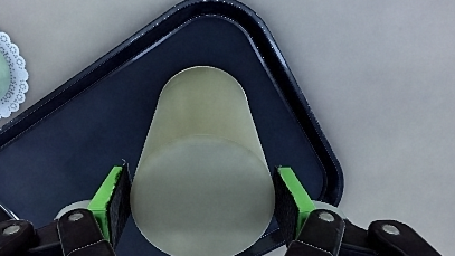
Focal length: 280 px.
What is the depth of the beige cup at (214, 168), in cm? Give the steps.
Actual span: about 6.2 cm
Opposite edges: (144, 146), (273, 187)
Apparent span = sqrt((273 - 144)^2 + (187 - 146)^2) = 135 px
Distance = focal length * actual span / apparent span = 280 * 6.2 / 135 = 12.9 cm
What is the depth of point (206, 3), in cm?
23.7
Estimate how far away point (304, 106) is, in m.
0.263
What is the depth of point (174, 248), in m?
0.134
